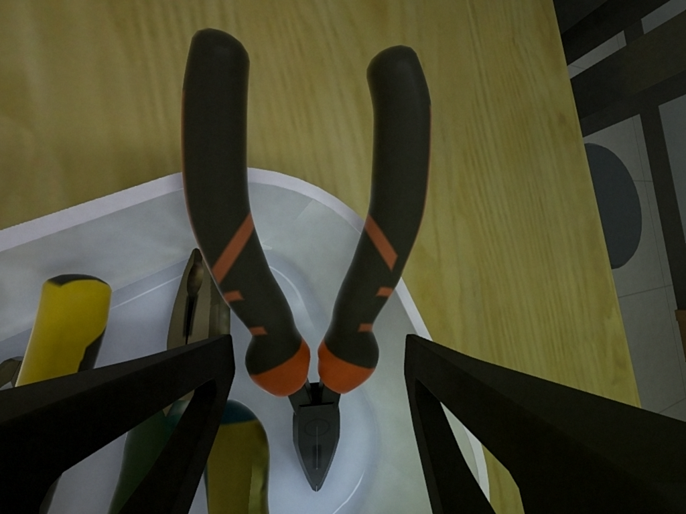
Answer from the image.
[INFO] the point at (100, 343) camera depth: 9.0 centimetres
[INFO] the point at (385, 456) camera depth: 14.8 centimetres
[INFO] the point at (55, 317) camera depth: 8.0 centimetres
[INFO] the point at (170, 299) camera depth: 12.7 centimetres
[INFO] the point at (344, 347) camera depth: 9.8 centimetres
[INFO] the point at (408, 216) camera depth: 8.1 centimetres
